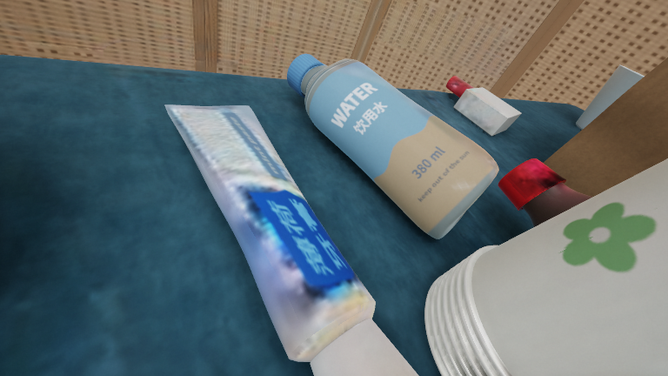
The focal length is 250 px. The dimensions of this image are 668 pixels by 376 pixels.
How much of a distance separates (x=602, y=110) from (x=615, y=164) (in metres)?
0.362

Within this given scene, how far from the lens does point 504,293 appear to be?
91 millimetres

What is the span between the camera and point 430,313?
0.120 meters

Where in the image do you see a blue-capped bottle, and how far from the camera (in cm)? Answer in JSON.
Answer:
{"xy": [354, 109], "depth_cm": 15.9}

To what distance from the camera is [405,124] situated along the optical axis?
0.148 meters

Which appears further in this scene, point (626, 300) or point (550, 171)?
point (550, 171)

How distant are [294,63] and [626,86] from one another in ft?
1.880

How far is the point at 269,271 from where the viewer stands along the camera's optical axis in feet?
0.308

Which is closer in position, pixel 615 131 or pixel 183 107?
pixel 183 107

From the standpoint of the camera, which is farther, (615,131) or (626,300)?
(615,131)

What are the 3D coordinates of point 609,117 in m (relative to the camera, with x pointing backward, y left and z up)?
(-0.223, -0.242, 0.062)

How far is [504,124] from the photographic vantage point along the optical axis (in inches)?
12.27

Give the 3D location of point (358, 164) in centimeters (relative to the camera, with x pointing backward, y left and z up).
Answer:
(-17.0, -1.7, 1.6)

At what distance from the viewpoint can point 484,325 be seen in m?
0.094

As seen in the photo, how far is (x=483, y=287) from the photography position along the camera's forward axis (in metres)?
0.100

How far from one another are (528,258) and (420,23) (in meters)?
0.952

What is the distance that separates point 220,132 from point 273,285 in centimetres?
10.5

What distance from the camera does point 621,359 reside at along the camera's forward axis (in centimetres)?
6.5
